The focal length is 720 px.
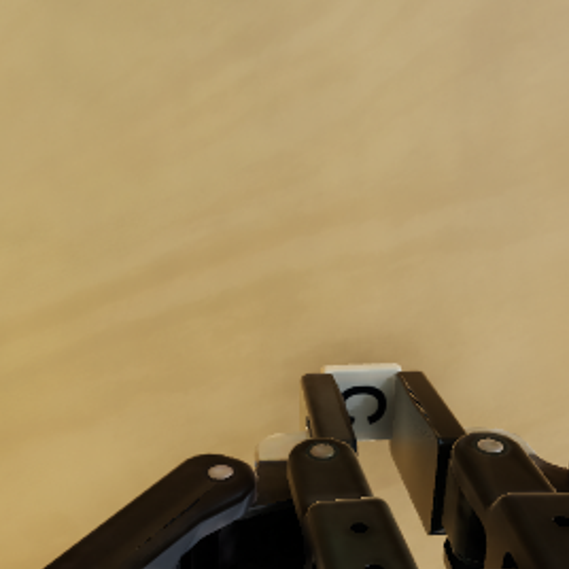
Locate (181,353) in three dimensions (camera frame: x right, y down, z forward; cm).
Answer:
(-2.9, 2.0, 19.4)

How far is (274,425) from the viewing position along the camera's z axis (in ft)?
0.664

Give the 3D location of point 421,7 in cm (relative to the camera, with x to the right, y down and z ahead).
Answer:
(3.0, -6.1, 17.8)

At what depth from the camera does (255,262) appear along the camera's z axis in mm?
190

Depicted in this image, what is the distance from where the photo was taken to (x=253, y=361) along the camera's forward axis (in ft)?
0.646

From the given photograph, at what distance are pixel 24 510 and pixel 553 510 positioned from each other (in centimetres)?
16.0

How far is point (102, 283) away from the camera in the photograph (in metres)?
0.188

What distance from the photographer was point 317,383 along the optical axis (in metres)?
0.159

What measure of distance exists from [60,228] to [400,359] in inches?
3.83

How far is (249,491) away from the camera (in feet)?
0.372

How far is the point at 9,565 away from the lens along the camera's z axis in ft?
0.682

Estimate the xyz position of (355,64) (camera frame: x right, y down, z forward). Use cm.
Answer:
(1.6, -5.0, 18.0)

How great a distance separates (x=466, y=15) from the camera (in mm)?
179

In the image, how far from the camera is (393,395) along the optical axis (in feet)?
0.549
